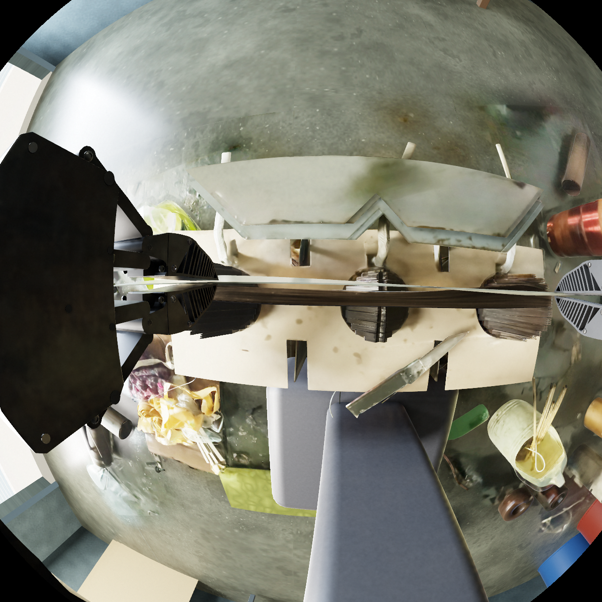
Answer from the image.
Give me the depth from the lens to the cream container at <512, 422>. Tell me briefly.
61.3 cm, roughly.
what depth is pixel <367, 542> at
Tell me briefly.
18.2 cm.
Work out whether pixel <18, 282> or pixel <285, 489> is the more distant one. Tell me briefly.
I'd go with pixel <285, 489>.
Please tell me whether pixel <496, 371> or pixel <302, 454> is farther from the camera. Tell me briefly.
pixel <302, 454>
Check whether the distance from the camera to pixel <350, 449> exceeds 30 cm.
yes
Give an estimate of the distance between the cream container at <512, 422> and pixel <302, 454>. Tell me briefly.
I'd say 72.2 cm.
